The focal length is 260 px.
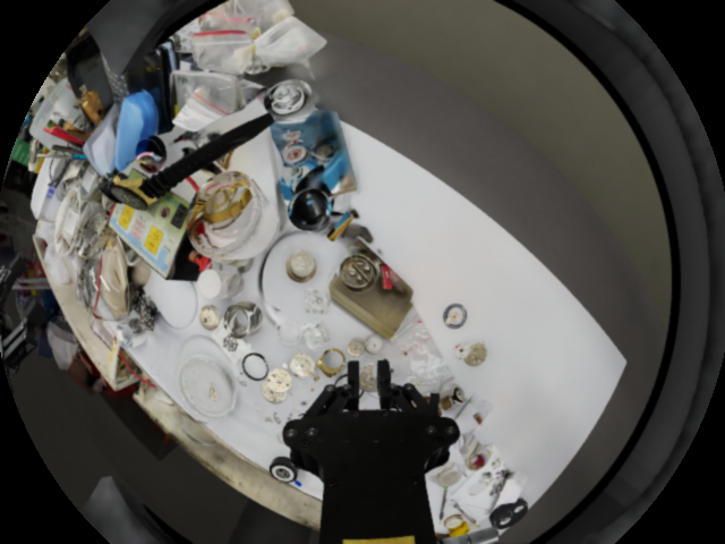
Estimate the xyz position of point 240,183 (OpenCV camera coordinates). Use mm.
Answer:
(-89, -65, 166)

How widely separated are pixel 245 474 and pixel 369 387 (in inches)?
16.87

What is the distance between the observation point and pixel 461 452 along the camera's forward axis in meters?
0.213

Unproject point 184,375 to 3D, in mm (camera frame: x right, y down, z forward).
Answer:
(-207, 120, 229)

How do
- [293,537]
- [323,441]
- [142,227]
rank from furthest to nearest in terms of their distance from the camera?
[293,537] → [142,227] → [323,441]

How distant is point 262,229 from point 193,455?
0.476 m

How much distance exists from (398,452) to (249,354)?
189 mm

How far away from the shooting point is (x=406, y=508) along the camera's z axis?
0.227 ft

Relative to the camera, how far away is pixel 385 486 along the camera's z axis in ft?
0.262

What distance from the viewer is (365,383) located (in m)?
0.172

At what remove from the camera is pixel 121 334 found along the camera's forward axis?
210 millimetres

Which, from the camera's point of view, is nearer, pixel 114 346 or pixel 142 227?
pixel 142 227

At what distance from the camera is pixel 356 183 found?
0.236m

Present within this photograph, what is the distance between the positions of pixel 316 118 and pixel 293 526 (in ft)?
2.283

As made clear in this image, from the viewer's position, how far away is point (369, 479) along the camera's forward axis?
0.273ft

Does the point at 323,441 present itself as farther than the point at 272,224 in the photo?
No

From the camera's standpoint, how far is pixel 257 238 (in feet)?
0.558

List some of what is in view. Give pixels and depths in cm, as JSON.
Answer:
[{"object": "translucent round dish", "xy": [194, 373], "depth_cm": 23.0}]
